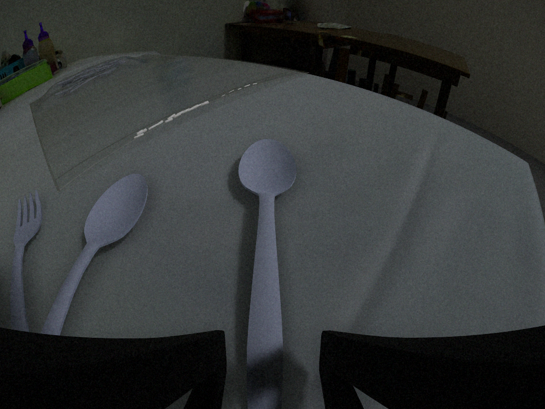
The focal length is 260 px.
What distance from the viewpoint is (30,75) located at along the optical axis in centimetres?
47.6

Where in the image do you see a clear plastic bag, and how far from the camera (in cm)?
(103,114), 22.5 cm

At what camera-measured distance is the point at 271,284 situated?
89 mm

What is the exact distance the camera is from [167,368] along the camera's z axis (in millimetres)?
30

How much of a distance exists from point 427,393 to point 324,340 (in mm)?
48

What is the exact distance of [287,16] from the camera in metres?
1.369

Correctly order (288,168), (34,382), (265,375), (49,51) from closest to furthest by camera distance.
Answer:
1. (34,382)
2. (265,375)
3. (288,168)
4. (49,51)

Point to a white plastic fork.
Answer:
(18, 301)

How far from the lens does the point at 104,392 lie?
0.053ft

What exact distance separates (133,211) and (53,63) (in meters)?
0.937

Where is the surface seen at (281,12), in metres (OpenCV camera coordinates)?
(0.067, -1.351, 1.498)

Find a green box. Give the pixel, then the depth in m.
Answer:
[15, 86], 0.447 m

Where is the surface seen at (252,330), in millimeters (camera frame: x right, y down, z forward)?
(-6, 41, 78)

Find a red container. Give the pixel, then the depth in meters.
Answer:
[268, 18], 1.431 meters

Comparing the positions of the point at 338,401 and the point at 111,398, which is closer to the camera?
the point at 111,398

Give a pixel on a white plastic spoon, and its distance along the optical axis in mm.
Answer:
[268,176], 145 mm

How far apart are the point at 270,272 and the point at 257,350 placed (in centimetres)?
2.9

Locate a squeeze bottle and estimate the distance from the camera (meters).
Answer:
[43,49], 0.513 meters

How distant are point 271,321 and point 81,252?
0.087 meters

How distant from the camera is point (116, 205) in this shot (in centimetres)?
12.5

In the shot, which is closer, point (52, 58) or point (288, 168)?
point (288, 168)

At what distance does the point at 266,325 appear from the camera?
3.12 inches

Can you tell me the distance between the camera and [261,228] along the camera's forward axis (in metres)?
0.106
